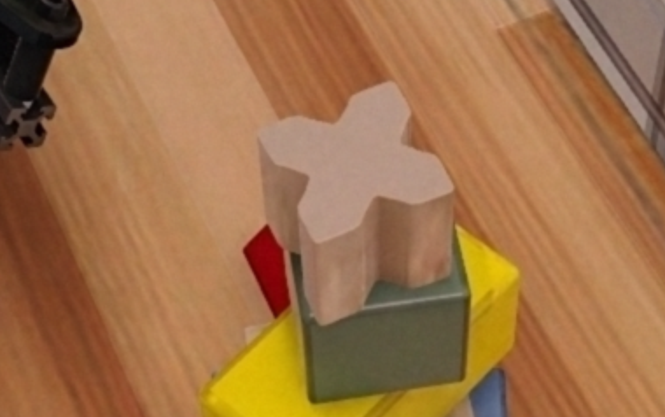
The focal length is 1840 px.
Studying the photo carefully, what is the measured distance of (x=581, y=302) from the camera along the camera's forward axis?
16.57 inches

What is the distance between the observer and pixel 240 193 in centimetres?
44.0

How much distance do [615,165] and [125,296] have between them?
4.78 inches

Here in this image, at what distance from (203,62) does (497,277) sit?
0.474 ft

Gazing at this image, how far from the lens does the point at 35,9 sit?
1.051 ft

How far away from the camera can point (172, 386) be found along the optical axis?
1.348 feet

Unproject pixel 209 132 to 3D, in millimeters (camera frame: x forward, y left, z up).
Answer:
(451, 30, 19)

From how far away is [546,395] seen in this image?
40.7cm

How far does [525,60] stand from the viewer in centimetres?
46.1

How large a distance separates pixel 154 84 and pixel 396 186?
0.18 meters

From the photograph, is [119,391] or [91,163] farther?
[91,163]

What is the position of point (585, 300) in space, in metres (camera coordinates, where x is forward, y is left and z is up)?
(0.421, -0.058, -0.021)

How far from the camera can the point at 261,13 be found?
0.47 meters

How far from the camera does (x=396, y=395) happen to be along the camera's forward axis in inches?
13.03

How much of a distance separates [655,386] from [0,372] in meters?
0.15

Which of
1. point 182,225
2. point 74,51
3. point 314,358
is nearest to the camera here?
point 314,358

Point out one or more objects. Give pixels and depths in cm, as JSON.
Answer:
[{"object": "green block", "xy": [424, 335], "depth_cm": 31.4}]
